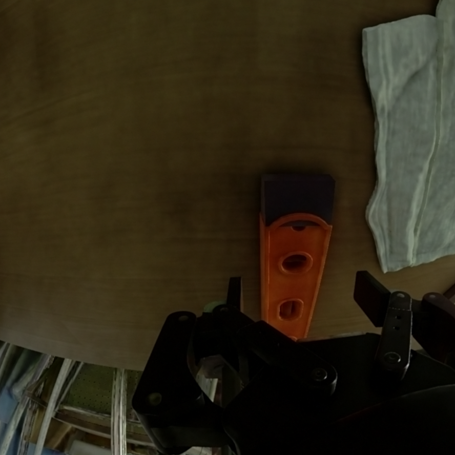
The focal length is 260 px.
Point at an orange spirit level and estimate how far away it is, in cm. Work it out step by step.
Position in the image: (283, 241)
Opposite edges: (260, 255), (325, 258)
Size in pixels = √((325 − 260)² + (258 − 255)²) = 65 px
Physical size ≈ 4.5 cm
Distance from the camera = focal length × physical size ÷ size in pixels = 260 × 4.5 ÷ 65 = 18.0 cm
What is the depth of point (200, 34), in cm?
9.8
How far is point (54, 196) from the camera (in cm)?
14.7
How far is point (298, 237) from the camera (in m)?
0.163
